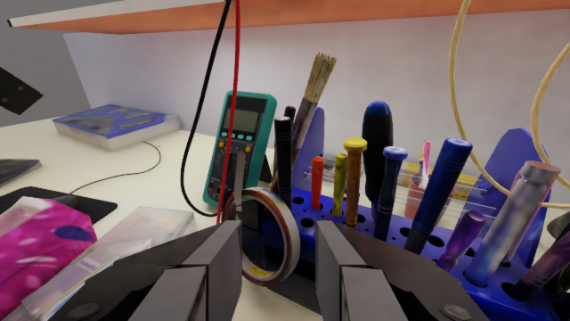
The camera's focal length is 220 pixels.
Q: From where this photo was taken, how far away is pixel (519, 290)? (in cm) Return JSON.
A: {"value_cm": 13.7}
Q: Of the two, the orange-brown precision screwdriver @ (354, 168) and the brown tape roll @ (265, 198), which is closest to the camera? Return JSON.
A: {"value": "orange-brown precision screwdriver"}
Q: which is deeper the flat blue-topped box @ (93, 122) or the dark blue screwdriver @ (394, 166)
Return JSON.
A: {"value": "flat blue-topped box"}
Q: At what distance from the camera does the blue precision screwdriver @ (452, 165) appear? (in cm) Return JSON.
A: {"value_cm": 12.1}
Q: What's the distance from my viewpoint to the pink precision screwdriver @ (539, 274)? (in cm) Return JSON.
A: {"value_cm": 12.7}
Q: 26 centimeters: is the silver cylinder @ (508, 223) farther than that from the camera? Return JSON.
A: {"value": false}
